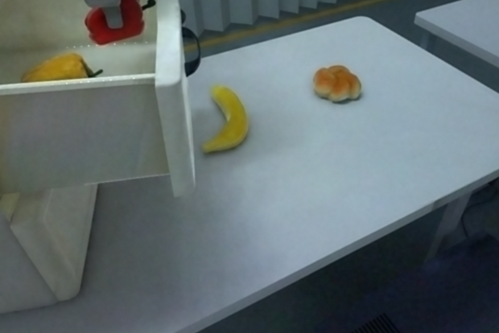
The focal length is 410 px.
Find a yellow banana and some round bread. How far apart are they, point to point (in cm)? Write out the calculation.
Yellow banana: pixel (235, 123), depth ~ 74.6 cm
Round bread: pixel (345, 85), depth ~ 83.5 cm
Offset in the image plane ~ 22.9 cm
Depth offset = 83.5 - 74.6 = 8.9 cm
Distance = sqrt(offset in the image plane**2 + depth offset**2) = sqrt(22.9**2 + 8.9**2) = 24.6 cm
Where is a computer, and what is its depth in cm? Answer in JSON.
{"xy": [474, 296], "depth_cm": 87.9}
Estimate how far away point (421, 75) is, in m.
0.923
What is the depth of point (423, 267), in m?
0.933
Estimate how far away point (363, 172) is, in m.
0.697
